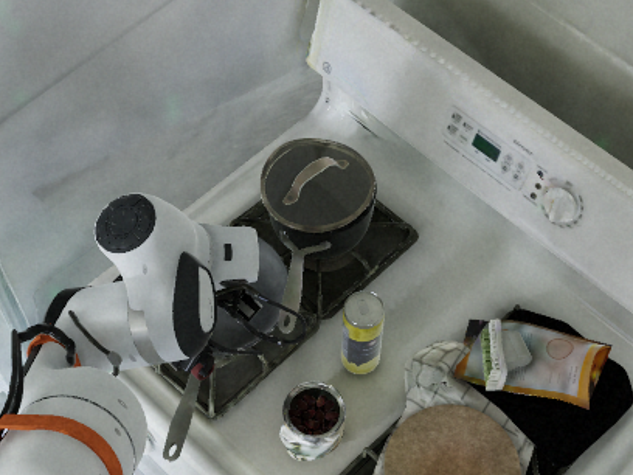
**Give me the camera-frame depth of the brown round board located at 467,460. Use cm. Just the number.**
143

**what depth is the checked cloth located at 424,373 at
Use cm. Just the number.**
149

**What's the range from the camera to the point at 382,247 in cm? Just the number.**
169

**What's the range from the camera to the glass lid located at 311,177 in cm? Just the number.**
153

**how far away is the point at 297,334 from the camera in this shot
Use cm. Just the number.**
160

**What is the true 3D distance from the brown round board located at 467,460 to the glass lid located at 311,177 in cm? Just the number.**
44

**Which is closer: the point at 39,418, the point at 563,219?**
point at 39,418

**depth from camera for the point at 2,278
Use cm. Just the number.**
157

